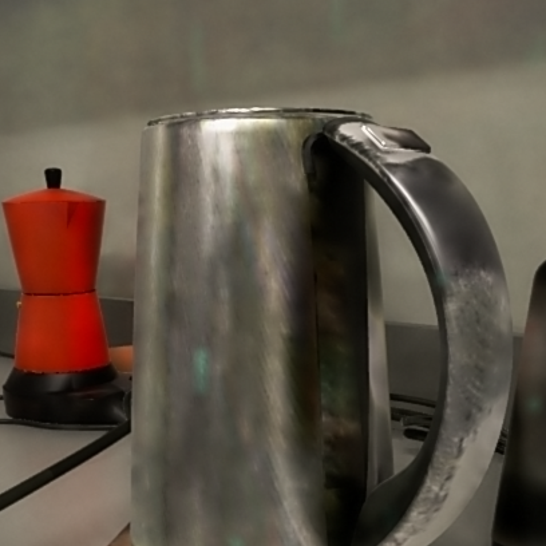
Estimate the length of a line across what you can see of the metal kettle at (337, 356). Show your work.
Physical size ≈ 17.7 cm
Endpoints: (132, 354), (512, 359)
Apparent size = √((512 − 132)² + (359 − 354)²) = 380 px
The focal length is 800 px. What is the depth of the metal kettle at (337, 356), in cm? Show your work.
Distance from the camera = focal length × physical size / apparent size = 800 × 17.7 / 380 = 37.3 cm
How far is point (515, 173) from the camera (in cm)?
65.7
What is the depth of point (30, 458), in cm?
67.9
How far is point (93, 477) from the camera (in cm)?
62.9
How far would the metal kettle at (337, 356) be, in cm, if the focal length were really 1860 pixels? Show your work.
Distance from the camera = focal length × physical size / apparent size = 1860 × 17.7 / 380 = 86.6 cm
